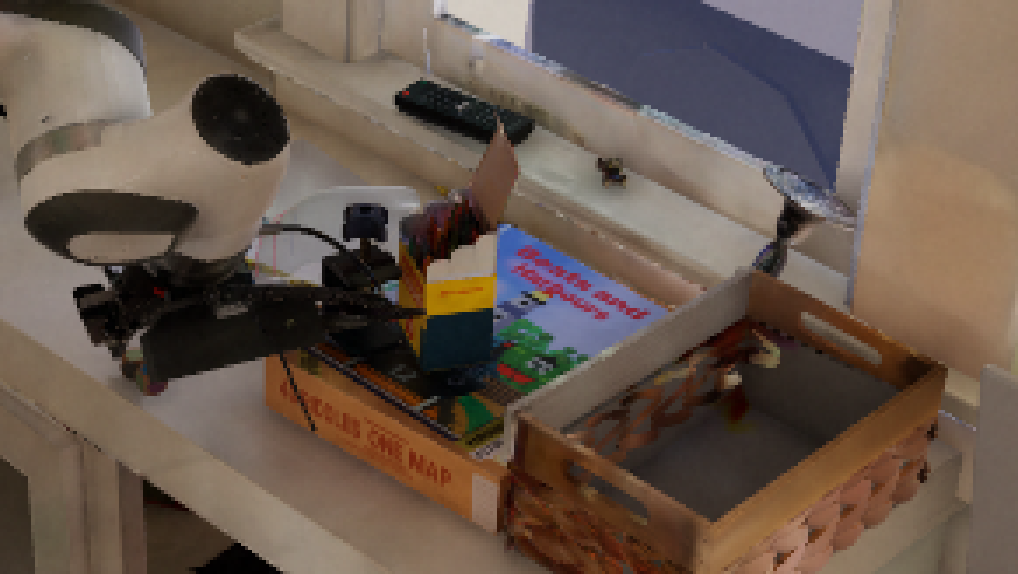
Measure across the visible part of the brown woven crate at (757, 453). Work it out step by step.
Physical size ≈ 22.6 cm
Opposite edges: (629, 336), (813, 573)
Size in the image = √((813 - 629)² + (573 - 336)²) = 300 px
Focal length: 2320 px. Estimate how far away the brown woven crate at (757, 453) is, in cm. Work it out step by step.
Distance from the camera = focal length × physical size / size in the image = 2320 × 22.6 / 300 = 174.8 cm
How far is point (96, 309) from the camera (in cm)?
172.7
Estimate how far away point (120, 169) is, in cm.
152.6
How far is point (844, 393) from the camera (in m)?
1.84
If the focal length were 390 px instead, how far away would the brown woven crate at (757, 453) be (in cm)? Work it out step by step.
Distance from the camera = focal length × physical size / size in the image = 390 × 22.6 / 300 = 29.4 cm
